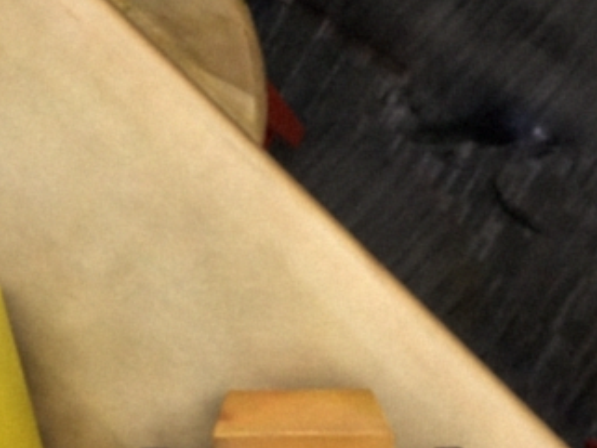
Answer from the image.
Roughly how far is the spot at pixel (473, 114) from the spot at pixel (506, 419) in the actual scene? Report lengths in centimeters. 102.9 cm
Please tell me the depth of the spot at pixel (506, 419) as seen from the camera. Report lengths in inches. 6.8 in
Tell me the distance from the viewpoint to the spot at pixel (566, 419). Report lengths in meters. 1.140 m
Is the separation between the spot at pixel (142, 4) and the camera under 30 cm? No
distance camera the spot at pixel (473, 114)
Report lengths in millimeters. 1142 mm
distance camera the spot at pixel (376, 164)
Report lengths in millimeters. 1141 mm
